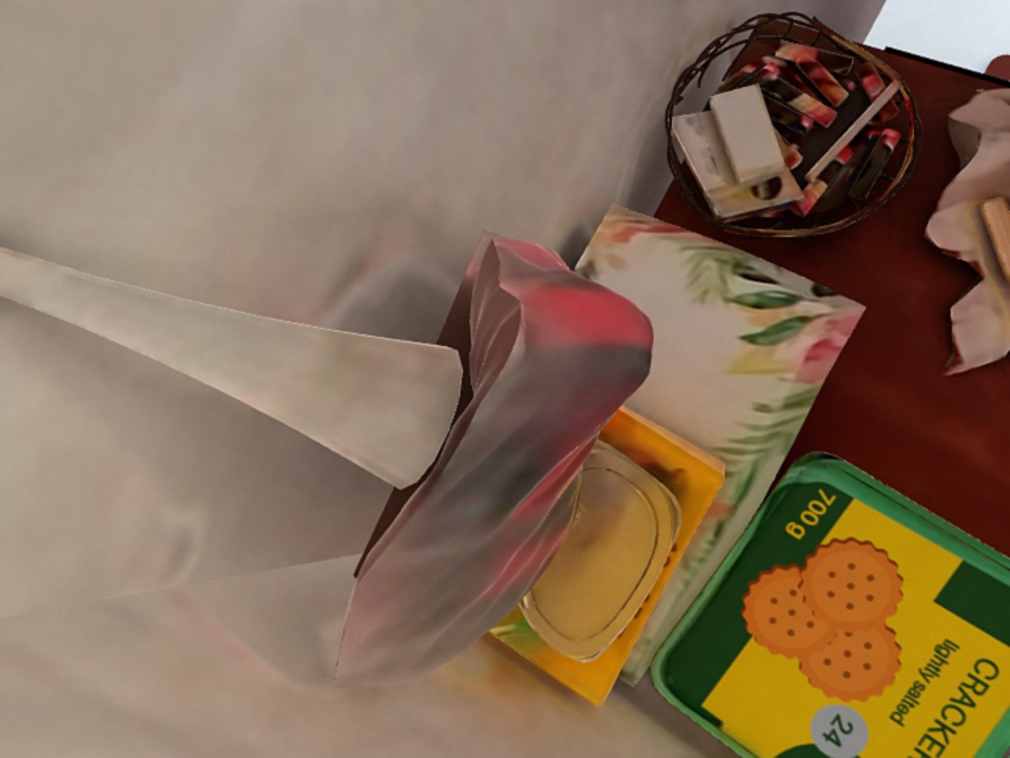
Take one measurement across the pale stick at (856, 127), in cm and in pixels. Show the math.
True span ≈ 9.8 cm
Endpoints: (807, 180), (898, 83)
Span in pixels = √((898 - 807)² + (180 - 83)²) = 133 px
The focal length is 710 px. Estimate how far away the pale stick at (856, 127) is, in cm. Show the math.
Depth = focal length × true span / span in pixels = 710 × 9.8 / 133 = 52.3 cm
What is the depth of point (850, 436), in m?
0.57
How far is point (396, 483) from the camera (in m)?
0.27
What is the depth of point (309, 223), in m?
0.32
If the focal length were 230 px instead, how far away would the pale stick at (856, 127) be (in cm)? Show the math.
Depth = focal length × true span / span in pixels = 230 × 9.8 / 133 = 16.9 cm
